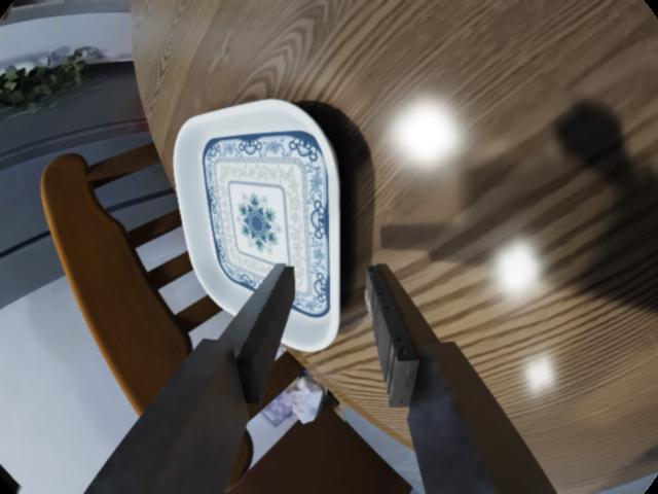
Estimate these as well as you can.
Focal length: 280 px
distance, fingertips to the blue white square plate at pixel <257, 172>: 3.8in
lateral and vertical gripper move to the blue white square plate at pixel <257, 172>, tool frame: left by 1.8in and up by 1.6in
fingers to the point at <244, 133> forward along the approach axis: 3.0in
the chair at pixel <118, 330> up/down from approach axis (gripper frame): down by 4.3in
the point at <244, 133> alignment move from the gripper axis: left by 2.2in and up by 2.6in
